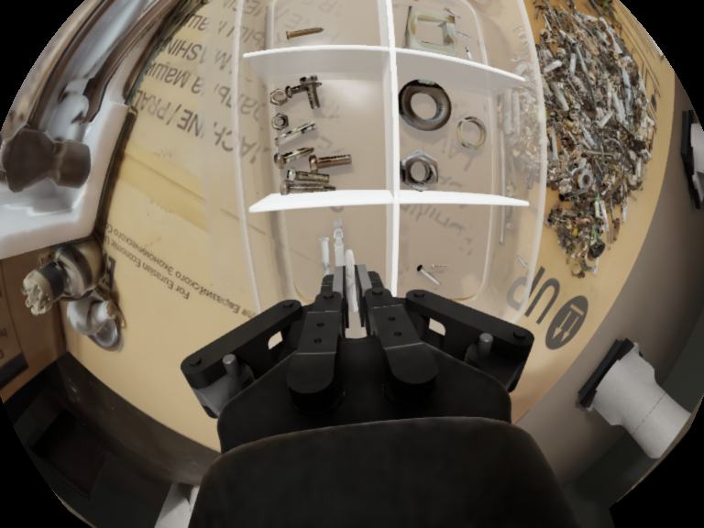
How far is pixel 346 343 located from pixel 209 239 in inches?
6.34

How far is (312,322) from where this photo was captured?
0.088m

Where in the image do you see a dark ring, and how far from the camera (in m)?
(427,88), 0.146 m

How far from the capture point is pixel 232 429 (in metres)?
0.051

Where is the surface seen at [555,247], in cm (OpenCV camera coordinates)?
(20.9, -1.7, 21.0)

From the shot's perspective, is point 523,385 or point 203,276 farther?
point 523,385

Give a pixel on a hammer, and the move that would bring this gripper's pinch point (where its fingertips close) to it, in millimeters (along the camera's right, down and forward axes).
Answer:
[73,173], offset (-221, -84, -45)

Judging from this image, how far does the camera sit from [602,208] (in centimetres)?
17.9

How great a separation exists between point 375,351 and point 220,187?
6.57 inches

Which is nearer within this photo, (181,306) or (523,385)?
(181,306)

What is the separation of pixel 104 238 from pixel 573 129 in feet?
1.604

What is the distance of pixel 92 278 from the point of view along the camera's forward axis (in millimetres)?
159

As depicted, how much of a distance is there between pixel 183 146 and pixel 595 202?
1.238 feet

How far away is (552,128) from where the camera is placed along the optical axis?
0.166 metres

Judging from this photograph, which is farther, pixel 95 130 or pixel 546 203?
pixel 546 203

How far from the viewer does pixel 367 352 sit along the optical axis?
0.262 ft

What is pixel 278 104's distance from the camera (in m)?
0.149

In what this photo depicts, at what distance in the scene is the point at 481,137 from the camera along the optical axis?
164 mm

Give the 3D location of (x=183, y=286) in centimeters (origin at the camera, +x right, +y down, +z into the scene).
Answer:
(-15.3, 2.0, 20.1)
